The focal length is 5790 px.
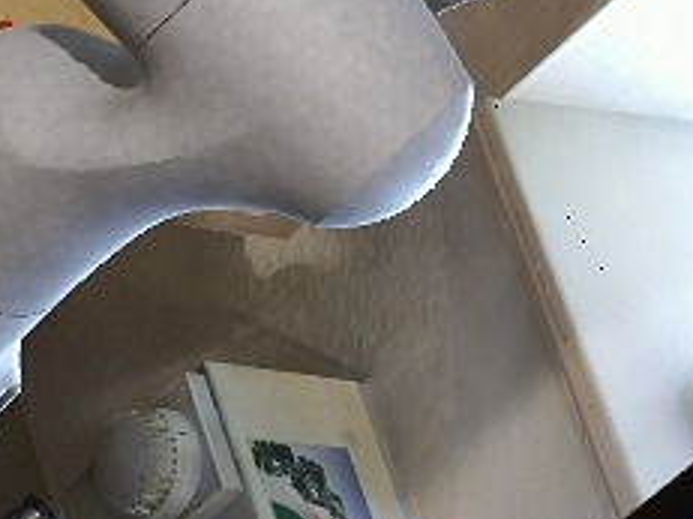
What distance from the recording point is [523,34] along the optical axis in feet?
10.833

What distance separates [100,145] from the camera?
2.511m

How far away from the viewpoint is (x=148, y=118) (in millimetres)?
2498

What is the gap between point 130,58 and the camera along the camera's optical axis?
2574mm

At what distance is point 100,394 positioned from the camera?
3.545 metres

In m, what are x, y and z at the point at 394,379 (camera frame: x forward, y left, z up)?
(3.348, -0.028, -0.069)

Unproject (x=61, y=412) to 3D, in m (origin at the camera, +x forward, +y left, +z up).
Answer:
(3.571, 0.176, -0.094)

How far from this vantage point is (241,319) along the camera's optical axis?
11.335ft

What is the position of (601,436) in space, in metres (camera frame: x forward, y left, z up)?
(3.198, -0.140, -0.098)

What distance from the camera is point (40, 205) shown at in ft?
8.325

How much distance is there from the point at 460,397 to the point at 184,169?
828 mm

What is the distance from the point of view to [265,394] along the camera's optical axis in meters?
3.301

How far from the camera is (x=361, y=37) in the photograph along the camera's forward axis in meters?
2.459
